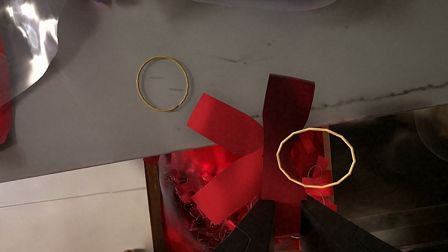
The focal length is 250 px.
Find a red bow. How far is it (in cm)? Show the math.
Location: (264, 153)
Edges: (267, 83), (276, 237)
Span in the image = √((276 - 267)² + (237 - 83)²) = 154 px
Actual span ≈ 5.9 cm
Depth = focal length × actual span / span in the image = 250 × 5.9 / 154 = 9.6 cm
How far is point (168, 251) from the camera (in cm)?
44.3
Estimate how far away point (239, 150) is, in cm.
10.9
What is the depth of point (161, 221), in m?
0.42
